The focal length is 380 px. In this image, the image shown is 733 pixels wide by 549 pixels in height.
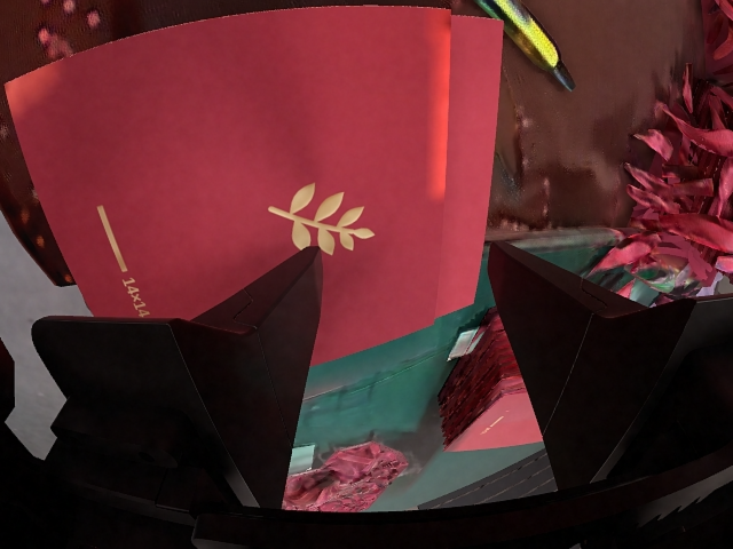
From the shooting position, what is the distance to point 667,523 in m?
0.033

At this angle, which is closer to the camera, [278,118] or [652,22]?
[278,118]

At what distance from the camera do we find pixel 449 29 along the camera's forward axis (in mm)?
106

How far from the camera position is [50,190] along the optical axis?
85 mm

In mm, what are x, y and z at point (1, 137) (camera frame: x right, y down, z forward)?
(-160, -60, 104)

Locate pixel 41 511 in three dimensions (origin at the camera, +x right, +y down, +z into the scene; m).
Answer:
(-0.051, 0.037, 0.036)

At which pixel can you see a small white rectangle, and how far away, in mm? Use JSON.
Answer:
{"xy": [462, 343], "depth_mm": 317}

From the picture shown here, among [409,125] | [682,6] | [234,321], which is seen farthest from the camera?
[682,6]

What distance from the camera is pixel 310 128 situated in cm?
10.9

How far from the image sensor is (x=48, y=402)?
0.890 meters

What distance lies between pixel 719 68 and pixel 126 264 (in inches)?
18.31

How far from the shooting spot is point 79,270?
0.335 feet

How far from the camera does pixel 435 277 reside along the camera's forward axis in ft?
0.551

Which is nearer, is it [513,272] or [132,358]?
[132,358]

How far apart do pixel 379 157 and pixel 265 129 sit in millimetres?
40

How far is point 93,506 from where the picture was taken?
0.129ft

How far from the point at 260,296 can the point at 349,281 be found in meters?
0.076

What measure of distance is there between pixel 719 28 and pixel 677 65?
0.065 metres
